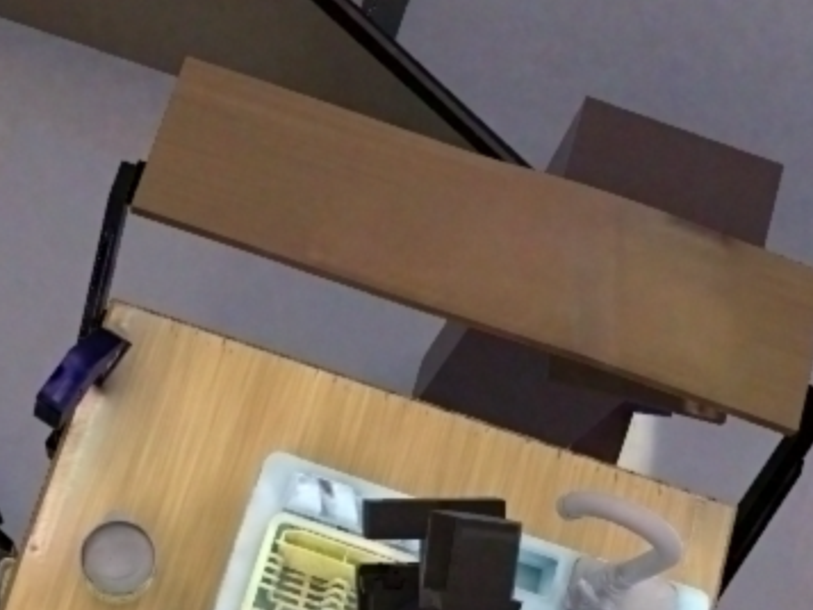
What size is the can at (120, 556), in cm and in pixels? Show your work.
Actual span ~ 6.8 cm
Edges: (89, 589), (147, 530)
Apparent span = sqrt((147 - 89)**2 + (589 - 530)**2) = 83 px
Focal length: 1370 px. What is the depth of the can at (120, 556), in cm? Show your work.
Distance = focal length * actual span / apparent span = 1370 * 6.8 / 83 = 112.2 cm
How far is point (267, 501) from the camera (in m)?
1.113
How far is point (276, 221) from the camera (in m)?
1.174
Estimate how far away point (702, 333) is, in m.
1.187
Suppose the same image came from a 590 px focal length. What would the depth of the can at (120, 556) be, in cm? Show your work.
Distance = focal length * actual span / apparent span = 590 * 6.8 / 83 = 48.3 cm
